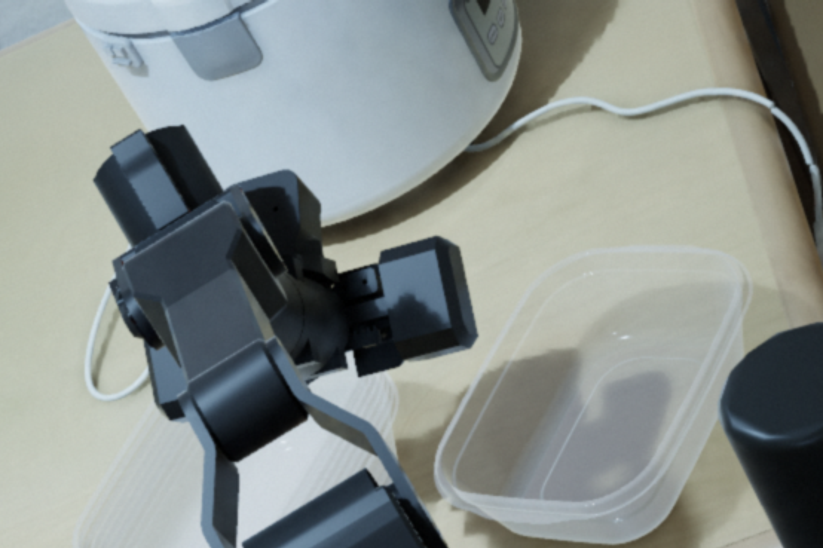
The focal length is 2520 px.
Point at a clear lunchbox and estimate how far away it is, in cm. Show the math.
Position in the image: (574, 434)
Edge pixels: (526, 535), (672, 245)
Apparent span = √((672 − 526)² + (535 − 245)²) = 325 px
Physical span ≈ 19.6 cm
Distance from the camera = focal length × physical span / apparent span = 2520 × 19.6 / 325 = 152.0 cm
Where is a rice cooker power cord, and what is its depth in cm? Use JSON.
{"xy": [697, 92], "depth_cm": 164.0}
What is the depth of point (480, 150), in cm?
172.4
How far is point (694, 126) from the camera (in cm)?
163.2
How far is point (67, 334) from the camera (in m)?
1.802
